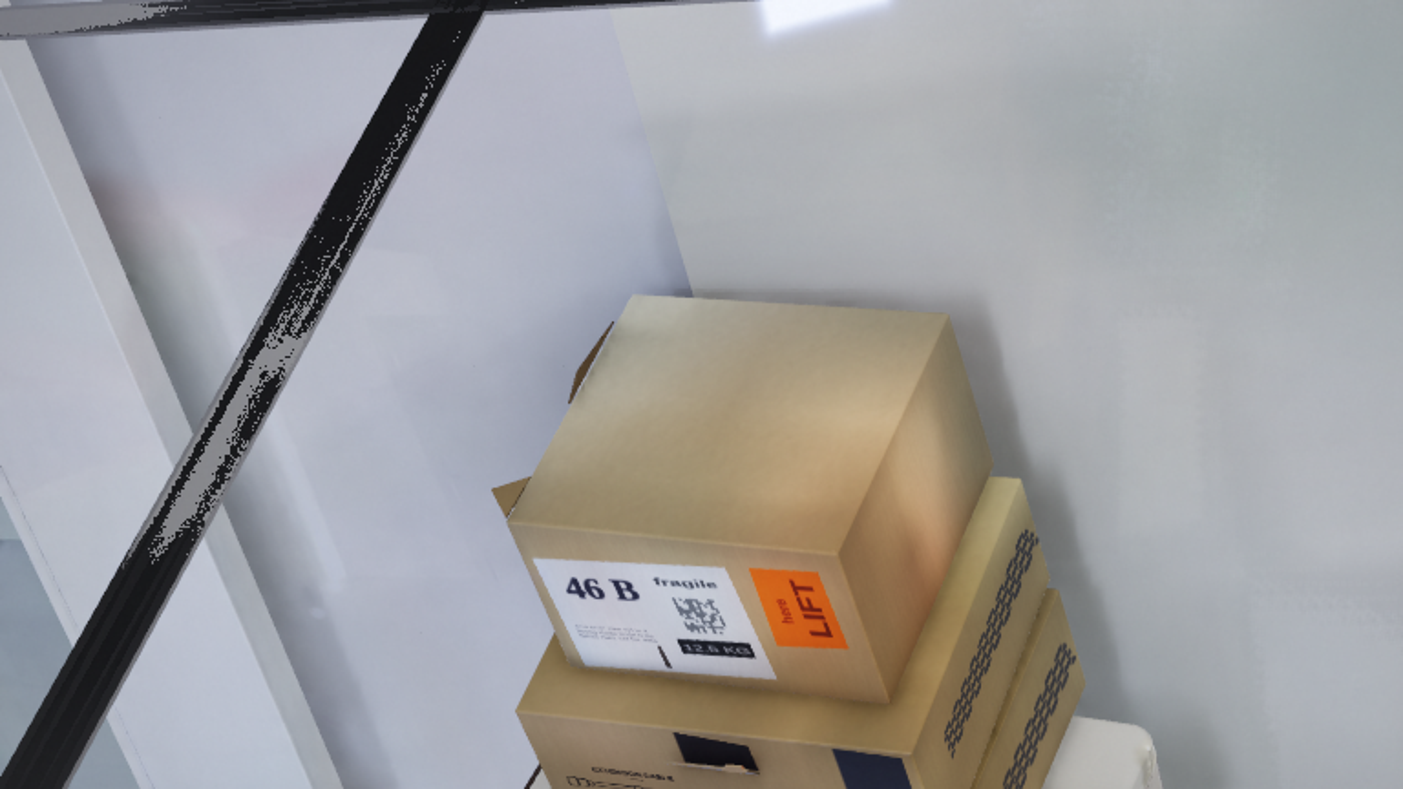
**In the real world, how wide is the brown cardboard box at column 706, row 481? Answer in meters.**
The span of the brown cardboard box at column 706, row 481 from edge to edge is 0.32 m.

